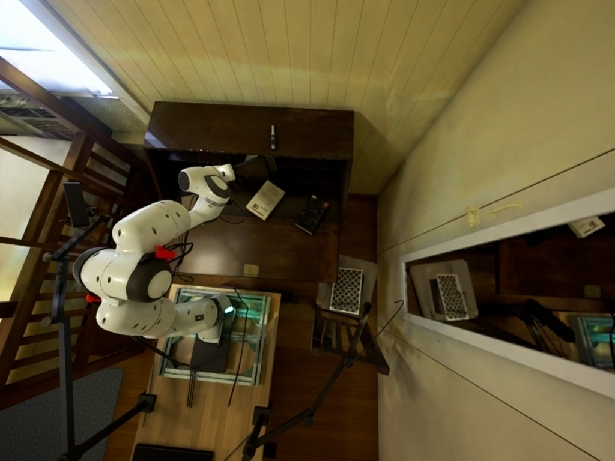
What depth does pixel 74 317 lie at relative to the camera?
127.8 cm

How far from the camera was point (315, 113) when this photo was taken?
3.500ft

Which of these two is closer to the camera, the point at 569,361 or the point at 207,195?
the point at 569,361

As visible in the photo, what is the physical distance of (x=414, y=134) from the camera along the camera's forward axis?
1240 millimetres

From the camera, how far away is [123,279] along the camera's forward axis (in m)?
0.477

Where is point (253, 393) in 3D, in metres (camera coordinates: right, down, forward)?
(-0.263, 0.798, 1.059)

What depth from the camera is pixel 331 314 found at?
185.4cm

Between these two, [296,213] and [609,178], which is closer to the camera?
[609,178]

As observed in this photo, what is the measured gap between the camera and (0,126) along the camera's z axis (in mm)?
1398

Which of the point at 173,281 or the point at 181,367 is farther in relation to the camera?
the point at 173,281

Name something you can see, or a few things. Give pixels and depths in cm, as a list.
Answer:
- black thick book (322, 210): 118.6 cm
- checkered board (346, 295): 138.7 cm

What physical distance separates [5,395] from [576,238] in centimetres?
214.8

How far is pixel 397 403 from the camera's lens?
4.401 feet

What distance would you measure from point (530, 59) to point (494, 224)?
0.484 meters

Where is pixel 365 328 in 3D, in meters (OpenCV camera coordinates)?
(0.338, 0.570, 1.262)

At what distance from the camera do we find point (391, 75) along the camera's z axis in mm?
910

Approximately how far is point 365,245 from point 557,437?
5.036 ft

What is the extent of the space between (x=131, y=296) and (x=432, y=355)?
118.8cm
